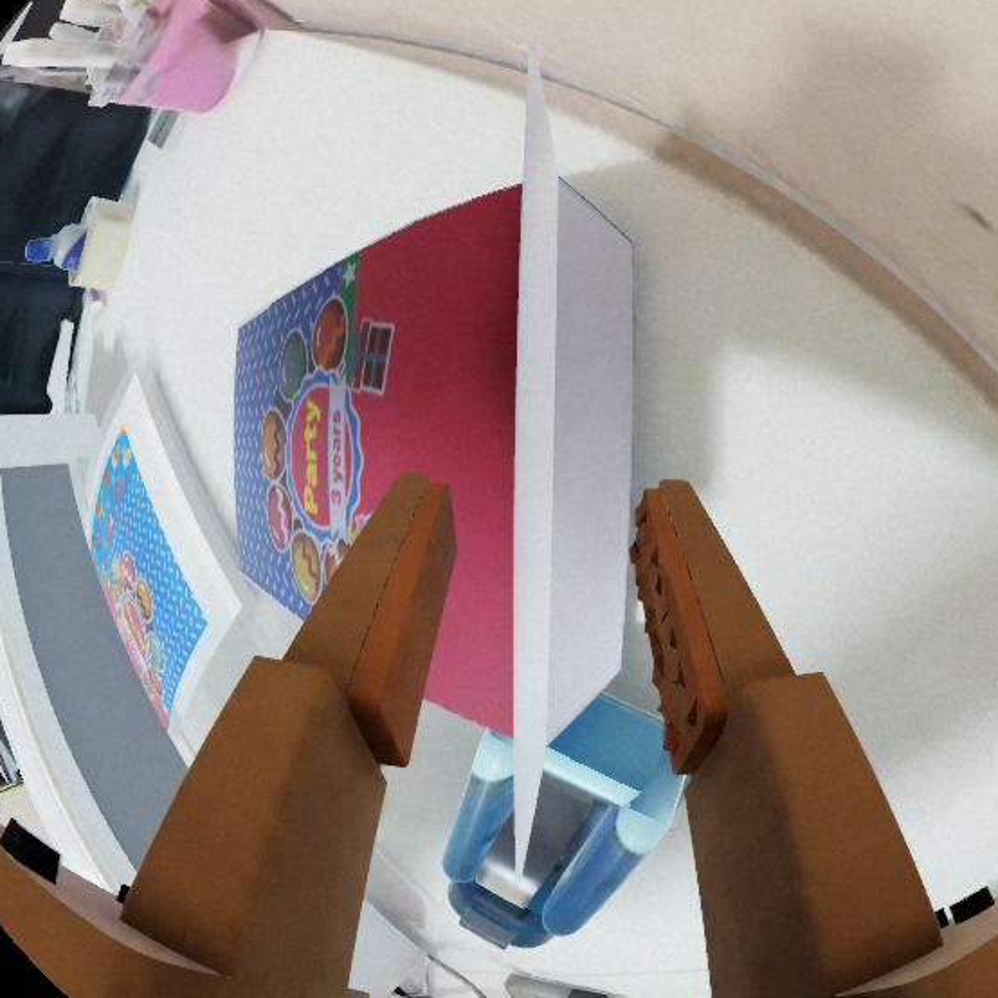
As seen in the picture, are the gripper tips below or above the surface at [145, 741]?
Above.

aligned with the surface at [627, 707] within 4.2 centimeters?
No.

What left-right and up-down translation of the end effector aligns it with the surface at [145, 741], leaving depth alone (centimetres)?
Left by 25.6 centimeters / down by 20.9 centimeters.

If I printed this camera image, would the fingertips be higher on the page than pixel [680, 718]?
Yes.

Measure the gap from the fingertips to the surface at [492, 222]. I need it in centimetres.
6.8 centimeters.

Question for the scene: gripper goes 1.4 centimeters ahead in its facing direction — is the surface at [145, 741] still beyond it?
Yes.

